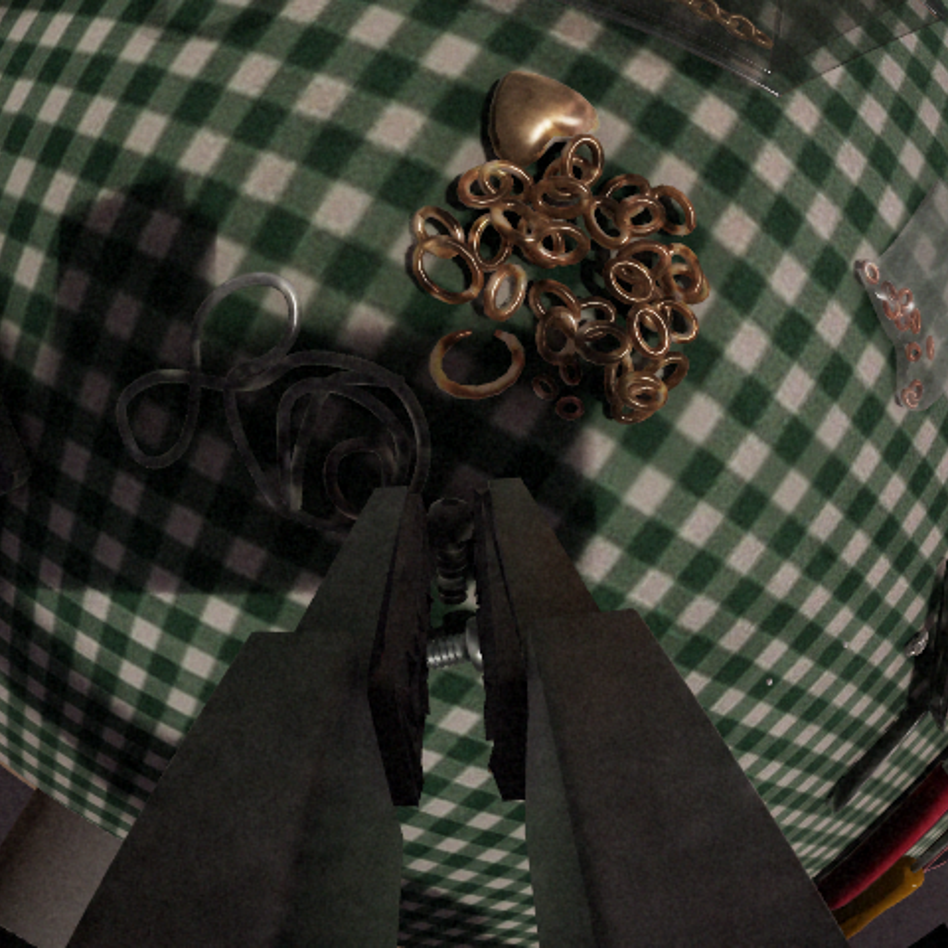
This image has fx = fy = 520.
The distance from the fingertips to the red handled hole punch pliers located at [852, 873] is 0.273 metres.
The small clear plastic bag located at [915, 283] is positioned to the gripper's right.
The planar move that aligns the end effector with the coiled silver cord located at [289, 486] is 0.028 metres to the left and 0.001 metres up.
The coiled silver cord located at [289, 486] has a depth from the camera of 0.088 metres.
Along the camera's viewing axis, the small clear plastic bag is 0.074 metres out.
